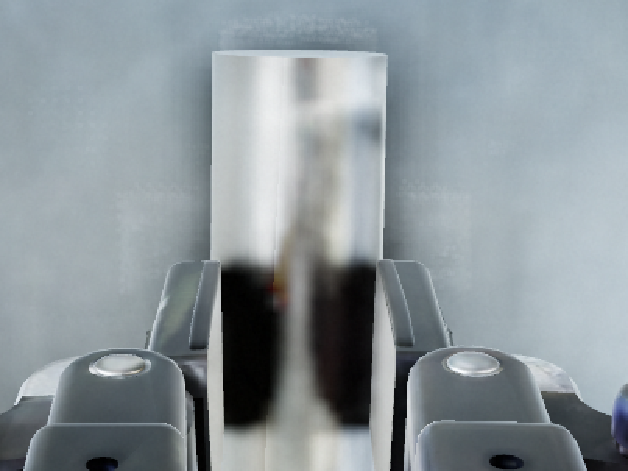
Give me the range from the camera to the spot at <510, 27>.
Options: 85.9 centimeters | 18.9 centimeters | 40.2 centimeters | 8.8 centimeters
-> 18.9 centimeters
Please report how much more distance separates the camera from the spot at <59, 64> than from the spot at <423, 323>.
Options: 0.9 centimeters | 1.9 centimeters | 4.0 centimeters
-> 4.0 centimeters
What's the distance to the spot at <504, 100> from the camera position?
Options: 19.1 centimeters | 11.8 centimeters
-> 19.1 centimeters
Estimate the distance from the camera to the spot at <245, 203>.
Options: 10.2 centimeters | 16.9 centimeters | 6.2 centimeters
-> 16.9 centimeters
How far away does the spot at <299, 66> sit from the point where this was shot?
Options: 28.1 centimeters | 16.4 centimeters
-> 16.4 centimeters
